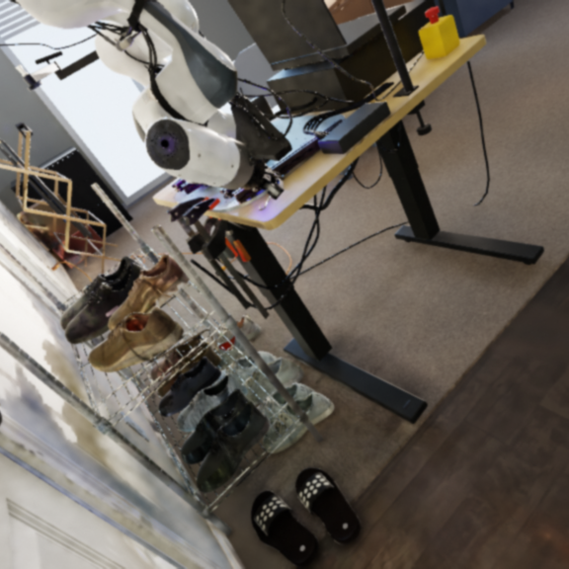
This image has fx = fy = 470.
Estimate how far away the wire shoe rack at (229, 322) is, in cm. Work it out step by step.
Physical span ≈ 40.4 cm
Opposite edges: (109, 437), (230, 315)
Apparent span = √((230 - 109)² + (437 - 315)²) = 172 px
Depth = focal length · physical span / apparent span = 470 · 40.4 / 172 = 110.4 cm
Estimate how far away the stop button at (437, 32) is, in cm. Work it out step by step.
Physical span ≈ 10.1 cm
Opposite edges: (420, 37), (456, 27)
Apparent span = √((456 - 420)² + (37 - 27)²) = 37 px
Depth = focal length · physical span / apparent span = 470 · 10.1 / 37 = 128.3 cm
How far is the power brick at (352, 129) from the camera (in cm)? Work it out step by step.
Physical span ≈ 19.3 cm
Opposite edges: (324, 153), (385, 101)
Apparent span = √((385 - 324)² + (153 - 101)²) = 80 px
Depth = focal length · physical span / apparent span = 470 · 19.3 / 80 = 113.4 cm
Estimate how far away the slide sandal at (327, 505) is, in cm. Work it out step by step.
Physical span ≈ 9.4 cm
Opposite edges: (316, 515), (342, 493)
Apparent span = √((342 - 316)² + (515 - 493)²) = 34 px
Depth = focal length · physical span / apparent span = 470 · 9.4 / 34 = 129.9 cm
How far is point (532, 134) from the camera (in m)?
2.49
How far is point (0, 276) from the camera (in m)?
1.64
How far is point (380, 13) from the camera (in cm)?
108.8
